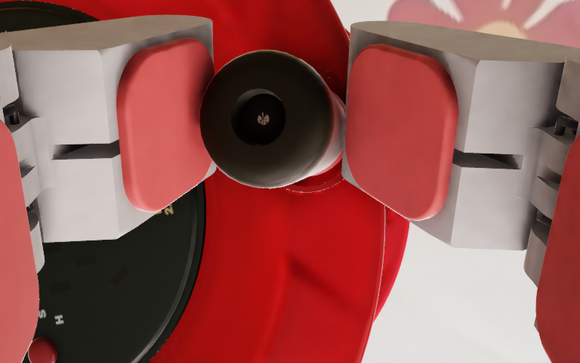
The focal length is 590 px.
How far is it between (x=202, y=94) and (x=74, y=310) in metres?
0.100

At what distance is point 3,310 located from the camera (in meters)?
0.068

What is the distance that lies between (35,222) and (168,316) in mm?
86

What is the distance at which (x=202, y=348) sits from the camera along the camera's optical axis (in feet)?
0.571

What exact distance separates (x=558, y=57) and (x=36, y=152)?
3.46 inches

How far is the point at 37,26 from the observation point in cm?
18.7

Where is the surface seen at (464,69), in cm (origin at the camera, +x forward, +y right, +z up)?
(9.7, 2.9, 1.8)

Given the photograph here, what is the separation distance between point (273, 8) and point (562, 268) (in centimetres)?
10.9

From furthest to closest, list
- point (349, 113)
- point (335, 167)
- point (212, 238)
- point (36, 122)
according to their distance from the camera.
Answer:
1. point (212, 238)
2. point (335, 167)
3. point (349, 113)
4. point (36, 122)

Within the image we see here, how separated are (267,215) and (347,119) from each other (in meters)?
0.047

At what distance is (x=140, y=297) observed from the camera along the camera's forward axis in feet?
0.591

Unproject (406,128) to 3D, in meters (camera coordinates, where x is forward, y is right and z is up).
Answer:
(0.109, 0.022, 0.010)

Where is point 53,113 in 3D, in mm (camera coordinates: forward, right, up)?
(97, -39, 11)

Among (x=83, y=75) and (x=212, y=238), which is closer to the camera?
(x=83, y=75)

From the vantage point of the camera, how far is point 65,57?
0.094 metres

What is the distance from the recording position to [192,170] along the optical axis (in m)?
0.123

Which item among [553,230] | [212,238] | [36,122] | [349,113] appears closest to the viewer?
[553,230]

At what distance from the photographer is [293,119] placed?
0.366 ft

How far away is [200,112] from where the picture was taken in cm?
11.7

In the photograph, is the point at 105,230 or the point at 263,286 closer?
the point at 105,230

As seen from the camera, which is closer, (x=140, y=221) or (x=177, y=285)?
(x=140, y=221)

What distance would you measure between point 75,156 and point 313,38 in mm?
77

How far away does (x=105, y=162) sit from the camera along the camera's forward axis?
0.102 m
